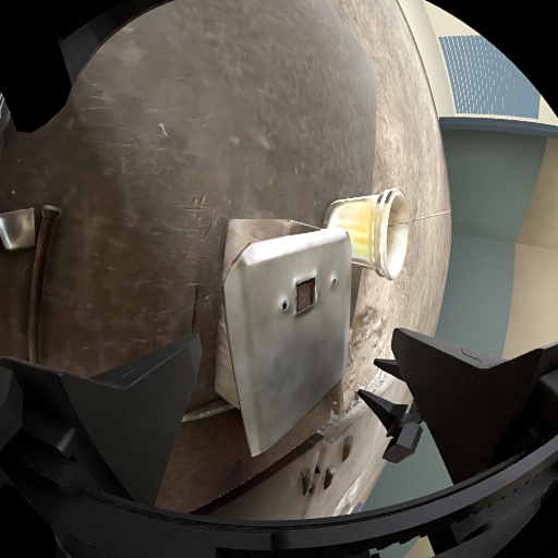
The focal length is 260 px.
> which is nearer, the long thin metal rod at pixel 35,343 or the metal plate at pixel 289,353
Looks like the long thin metal rod.
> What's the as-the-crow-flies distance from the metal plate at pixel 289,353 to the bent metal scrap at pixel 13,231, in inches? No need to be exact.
Just about 8 in.
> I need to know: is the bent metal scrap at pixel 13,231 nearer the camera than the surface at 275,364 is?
Yes
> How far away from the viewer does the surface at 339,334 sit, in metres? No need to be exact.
About 0.24 m.
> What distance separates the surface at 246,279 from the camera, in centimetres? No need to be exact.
Around 14 cm.
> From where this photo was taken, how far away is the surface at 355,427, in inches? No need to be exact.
23 in from the camera.
